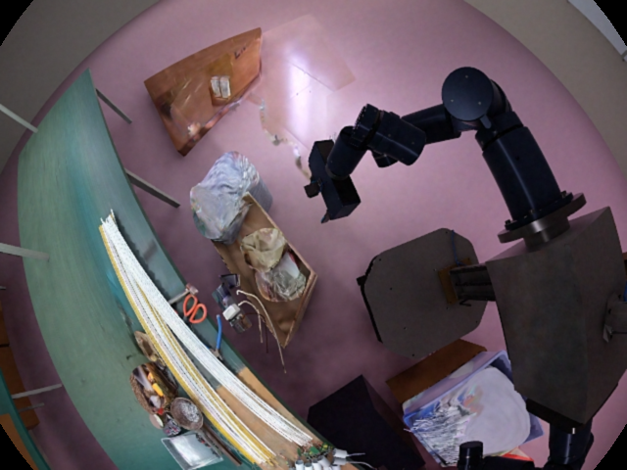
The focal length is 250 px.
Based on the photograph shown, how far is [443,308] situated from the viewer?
1027 mm

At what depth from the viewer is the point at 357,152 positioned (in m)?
0.401

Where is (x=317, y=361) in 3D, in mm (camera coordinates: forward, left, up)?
(1387, -27, -763)

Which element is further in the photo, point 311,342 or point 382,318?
point 311,342

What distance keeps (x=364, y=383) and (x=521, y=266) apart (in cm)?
119.8

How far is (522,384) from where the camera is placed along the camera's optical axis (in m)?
0.300

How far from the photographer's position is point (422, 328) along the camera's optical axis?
101.7cm

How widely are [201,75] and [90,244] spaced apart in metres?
1.737

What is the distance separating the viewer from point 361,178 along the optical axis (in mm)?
1592

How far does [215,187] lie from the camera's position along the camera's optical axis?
3.708 feet

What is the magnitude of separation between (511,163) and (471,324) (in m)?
1.011

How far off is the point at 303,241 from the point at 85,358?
1.379 m

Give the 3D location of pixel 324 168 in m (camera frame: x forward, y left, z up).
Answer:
(0.507, -0.023, 0.136)

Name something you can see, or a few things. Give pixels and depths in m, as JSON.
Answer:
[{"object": "red handled scissors", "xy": [186, 314], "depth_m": 0.716}]

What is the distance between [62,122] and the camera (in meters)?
1.029

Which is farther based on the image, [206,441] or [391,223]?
[391,223]

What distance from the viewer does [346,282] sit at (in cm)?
147.1
